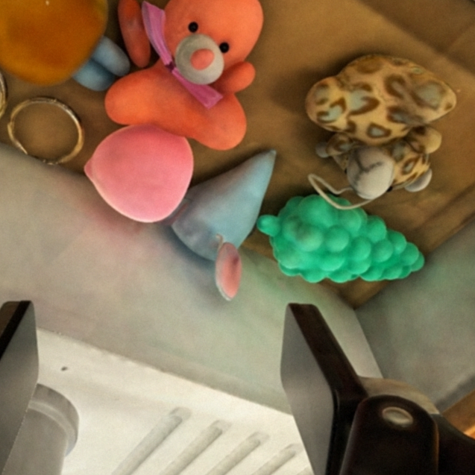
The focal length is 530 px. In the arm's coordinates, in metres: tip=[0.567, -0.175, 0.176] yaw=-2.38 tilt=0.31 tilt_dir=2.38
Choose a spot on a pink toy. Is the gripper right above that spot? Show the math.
Pink toy: pixel (148, 182)
Where the gripper would land: (155, 153)
Gap right in the image ≈ -0.003 m
Gap up in the image ≈ -0.009 m
Image right, in the arm's axes = (cos(yaw), sin(yaw)) = (cos(-2.38), sin(-2.38)) = (-0.724, -0.690)
Image up, in the arm's axes = (-sin(yaw), cos(yaw)) = (0.690, -0.724)
Move = gap right * image right + gap up * image up = -0.003 * (-0.724, -0.690) + (-0.009) * (0.690, -0.724) = (-0.004, 0.009) m
Target = tip + move = (0.567, -0.175) + (-0.004, 0.009) = (0.563, -0.166) m
Length of the move = sqrt((-0.004)^2 + 0.009^2) = 0.010 m
Lined up (within 0.02 m)? 0.010 < 0.02, so yes
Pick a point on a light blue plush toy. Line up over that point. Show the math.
Light blue plush toy: pixel (209, 227)
Where the gripper would land: (155, 153)
Gap right in the image ≈ 0.024 m
Gap up in the image ≈ -0.045 m
Image right, in the arm's axes = (cos(yaw), sin(yaw)) = (cos(-2.38), sin(-2.38)) = (-0.724, -0.690)
Image up, in the arm's axes = (-sin(yaw), cos(yaw)) = (0.690, -0.724)
Move = gap right * image right + gap up * image up = 0.024 * (-0.724, -0.690) + (-0.045) * (0.690, -0.724) = (-0.048, 0.016) m
Target = tip + move = (0.567, -0.175) + (-0.048, 0.016) = (0.519, -0.159) m
Length of the move = sqrt((-0.048)^2 + 0.016^2) = 0.051 m
Lined up to begin with (within 0.02 m)? 0.051 >= 0.02, so no
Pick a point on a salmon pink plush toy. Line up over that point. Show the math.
Salmon pink plush toy: pixel (218, 39)
Where the gripper would land: (155, 153)
Gap right in the image ≈ 0.022 m
Gap up in the image ≈ 0.044 m
Image right, in the arm's axes = (cos(yaw), sin(yaw)) = (cos(-2.38), sin(-2.38)) = (-0.724, -0.690)
Image up, in the arm's axes = (-sin(yaw), cos(yaw)) = (0.690, -0.724)
Move = gap right * image right + gap up * image up = 0.022 * (-0.724, -0.690) + 0.044 * (0.690, -0.724) = (0.014, -0.047) m
Target = tip + move = (0.567, -0.175) + (0.014, -0.047) = (0.581, -0.222) m
Length of the move = sqrt(0.014^2 + (-0.047)^2) = 0.049 m
Lined up to begin with (within 0.02 m)? 0.049 >= 0.02, so no
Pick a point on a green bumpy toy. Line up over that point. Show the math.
Green bumpy toy: pixel (341, 250)
Where the gripper would land: (155, 153)
Gap right in the image ≈ 0.085 m
Gap up in the image ≈ -0.054 m
Image right, in the arm's axes = (cos(yaw), sin(yaw)) = (cos(-2.38), sin(-2.38)) = (-0.724, -0.690)
Image up, in the arm's axes = (-sin(yaw), cos(yaw)) = (0.690, -0.724)
Move = gap right * image right + gap up * image up = 0.085 * (-0.724, -0.690) + (-0.054) * (0.690, -0.724) = (-0.099, -0.020) m
Target = tip + move = (0.567, -0.175) + (-0.099, -0.020) = (0.468, -0.195) m
Length of the move = sqrt((-0.099)^2 + (-0.020)^2) = 0.101 m
Lined up to begin with (within 0.02 m)? 0.101 >= 0.02, so no
